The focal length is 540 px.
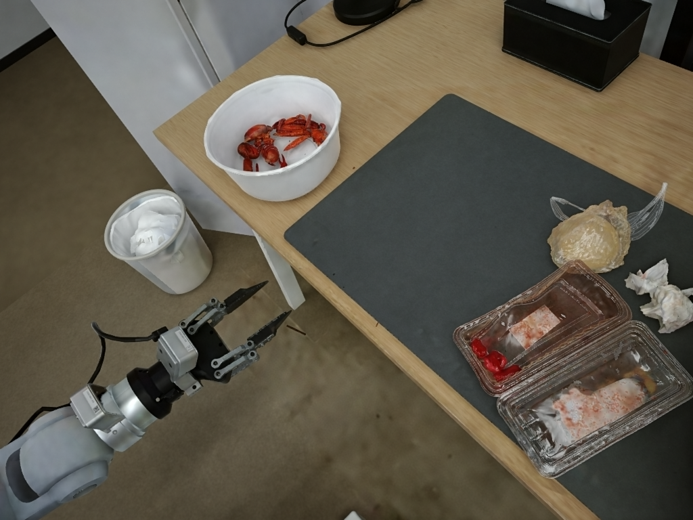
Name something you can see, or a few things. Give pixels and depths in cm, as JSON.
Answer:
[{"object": "tied clear plastic bag", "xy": [593, 237], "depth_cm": 69.4}, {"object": "crumpled white tissue", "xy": [681, 310], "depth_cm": 64.6}, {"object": "clear plastic takeout box", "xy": [570, 404], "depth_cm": 62.1}, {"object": "black desk lamp", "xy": [366, 8], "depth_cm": 111.3}, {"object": "white trash bin", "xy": [170, 242], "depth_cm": 156.6}]

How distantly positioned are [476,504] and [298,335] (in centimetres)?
66.5

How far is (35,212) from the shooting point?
2.170m

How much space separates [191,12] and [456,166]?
0.664 metres

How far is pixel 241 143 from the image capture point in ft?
3.190

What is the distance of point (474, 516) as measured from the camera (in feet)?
4.125

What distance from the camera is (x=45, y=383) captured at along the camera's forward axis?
1.717 metres

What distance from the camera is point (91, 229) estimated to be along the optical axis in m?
2.050

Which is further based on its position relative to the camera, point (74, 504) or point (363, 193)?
point (74, 504)

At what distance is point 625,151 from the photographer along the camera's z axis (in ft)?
2.682

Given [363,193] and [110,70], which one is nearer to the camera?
[363,193]

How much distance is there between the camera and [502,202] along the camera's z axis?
814 millimetres

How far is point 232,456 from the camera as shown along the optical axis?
145.8cm

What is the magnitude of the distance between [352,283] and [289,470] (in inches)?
32.03

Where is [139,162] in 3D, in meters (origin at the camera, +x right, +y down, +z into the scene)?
(-0.843, -0.396, 2.195)

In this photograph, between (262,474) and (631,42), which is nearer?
(631,42)

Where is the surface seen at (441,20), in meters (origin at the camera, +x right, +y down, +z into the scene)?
(0.191, -0.480, 1.080)

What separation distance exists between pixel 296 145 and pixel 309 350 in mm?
773
